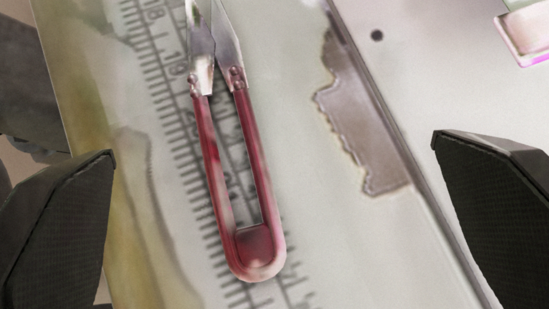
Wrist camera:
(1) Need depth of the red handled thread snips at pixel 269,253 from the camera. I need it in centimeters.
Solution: Maybe 12.7cm.
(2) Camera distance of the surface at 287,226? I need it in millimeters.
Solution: The surface at 287,226 sits about 138mm away.
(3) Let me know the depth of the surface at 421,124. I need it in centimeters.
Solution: Approximately 15.0cm.
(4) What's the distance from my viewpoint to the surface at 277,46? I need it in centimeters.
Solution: I'd say 15.9cm.
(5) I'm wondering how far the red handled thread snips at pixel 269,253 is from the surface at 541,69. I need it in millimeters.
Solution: Around 123mm.
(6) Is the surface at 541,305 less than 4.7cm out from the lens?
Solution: no
